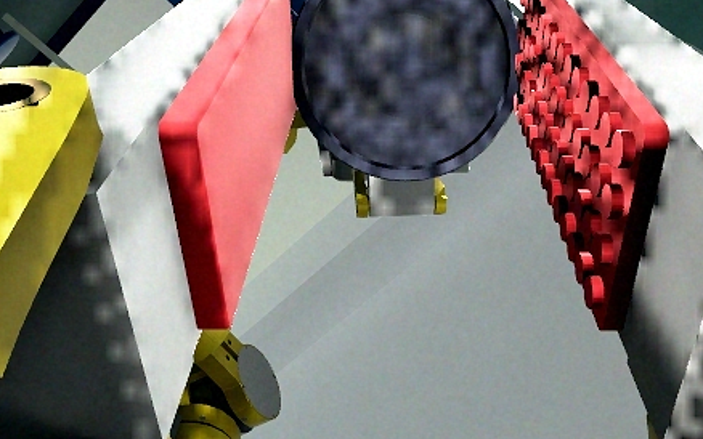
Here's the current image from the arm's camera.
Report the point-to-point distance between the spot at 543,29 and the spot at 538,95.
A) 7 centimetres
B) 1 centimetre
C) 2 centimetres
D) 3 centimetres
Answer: B)
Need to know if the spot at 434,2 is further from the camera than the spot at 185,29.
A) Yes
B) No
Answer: A)
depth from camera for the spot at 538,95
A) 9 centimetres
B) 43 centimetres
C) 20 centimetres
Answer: A)
